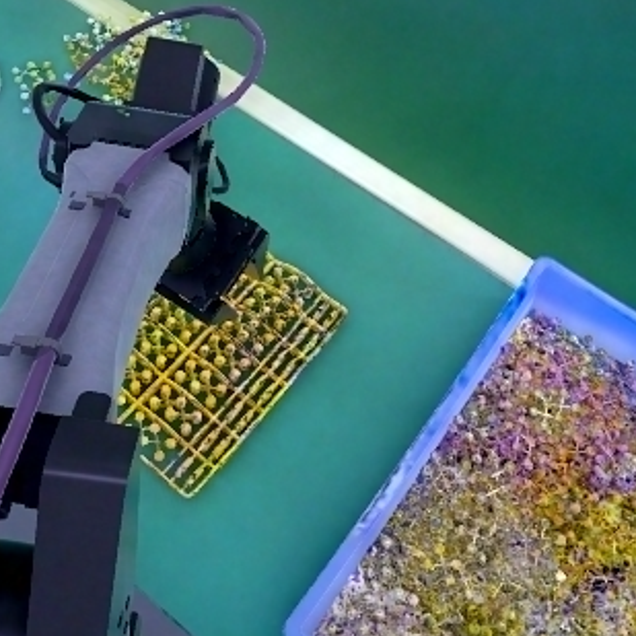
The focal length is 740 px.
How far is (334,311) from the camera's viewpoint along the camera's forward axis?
791 mm

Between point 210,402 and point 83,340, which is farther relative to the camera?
point 210,402

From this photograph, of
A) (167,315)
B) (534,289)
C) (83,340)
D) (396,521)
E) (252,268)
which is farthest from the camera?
(534,289)

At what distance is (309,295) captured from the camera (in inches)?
31.43

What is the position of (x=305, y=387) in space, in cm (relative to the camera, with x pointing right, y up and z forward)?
(-1.4, -7.1, 75.8)

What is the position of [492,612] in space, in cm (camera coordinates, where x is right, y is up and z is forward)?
(15.2, -25.8, 67.8)

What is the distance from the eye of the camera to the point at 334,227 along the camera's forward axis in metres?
0.86

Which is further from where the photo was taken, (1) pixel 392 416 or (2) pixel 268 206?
(2) pixel 268 206

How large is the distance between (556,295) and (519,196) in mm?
156

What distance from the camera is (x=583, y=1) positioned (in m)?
1.11

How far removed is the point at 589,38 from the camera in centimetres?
107.7

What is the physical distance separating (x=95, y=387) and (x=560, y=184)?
2.638ft

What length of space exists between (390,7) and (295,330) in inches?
20.99

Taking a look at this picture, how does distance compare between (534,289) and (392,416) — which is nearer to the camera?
(392,416)

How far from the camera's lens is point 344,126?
93.2 centimetres

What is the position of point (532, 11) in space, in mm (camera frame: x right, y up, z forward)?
(301, 435, 1088)

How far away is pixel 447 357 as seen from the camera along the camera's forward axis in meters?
0.80

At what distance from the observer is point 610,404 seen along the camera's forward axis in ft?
2.62

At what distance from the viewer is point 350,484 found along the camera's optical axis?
28.30 inches

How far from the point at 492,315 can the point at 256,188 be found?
303 millimetres

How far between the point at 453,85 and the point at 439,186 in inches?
6.81

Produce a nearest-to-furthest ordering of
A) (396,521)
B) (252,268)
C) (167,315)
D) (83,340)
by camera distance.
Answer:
(83,340)
(252,268)
(396,521)
(167,315)

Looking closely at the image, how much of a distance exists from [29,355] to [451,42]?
918 millimetres
